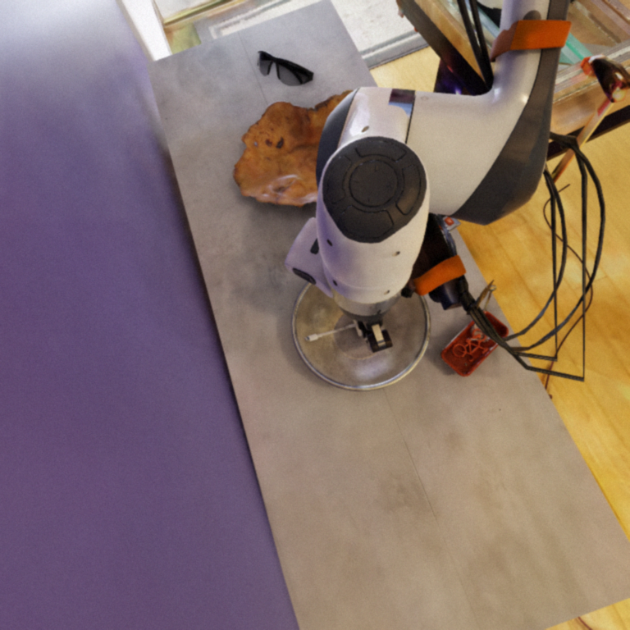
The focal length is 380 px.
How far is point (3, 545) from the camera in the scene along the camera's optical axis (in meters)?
0.163

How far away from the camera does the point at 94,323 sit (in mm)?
300

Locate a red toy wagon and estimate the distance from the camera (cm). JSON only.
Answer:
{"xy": [461, 367], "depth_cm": 54.9}

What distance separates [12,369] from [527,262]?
154.7cm

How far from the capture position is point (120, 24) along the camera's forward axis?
36.72 inches

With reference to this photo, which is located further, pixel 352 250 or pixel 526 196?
pixel 526 196

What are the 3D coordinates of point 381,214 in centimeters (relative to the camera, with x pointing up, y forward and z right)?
(6.5, 24.4, 4.3)

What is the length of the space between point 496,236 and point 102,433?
4.936 feet

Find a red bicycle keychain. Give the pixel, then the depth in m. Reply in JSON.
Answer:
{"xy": [472, 337], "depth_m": 0.555}

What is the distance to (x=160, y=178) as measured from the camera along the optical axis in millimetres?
709

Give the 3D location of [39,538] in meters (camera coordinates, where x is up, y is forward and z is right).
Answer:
(-0.108, 0.181, -0.133)

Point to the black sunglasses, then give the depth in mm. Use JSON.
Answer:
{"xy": [289, 69], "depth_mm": 759}

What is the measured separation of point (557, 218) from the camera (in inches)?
56.64

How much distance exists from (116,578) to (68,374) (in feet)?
0.417

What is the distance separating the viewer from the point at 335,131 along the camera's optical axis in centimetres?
30.8

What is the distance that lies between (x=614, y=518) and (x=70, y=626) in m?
0.614

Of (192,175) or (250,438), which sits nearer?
(250,438)

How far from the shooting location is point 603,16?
2.234ft

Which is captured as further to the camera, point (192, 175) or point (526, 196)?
point (192, 175)

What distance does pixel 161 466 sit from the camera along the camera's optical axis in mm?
315
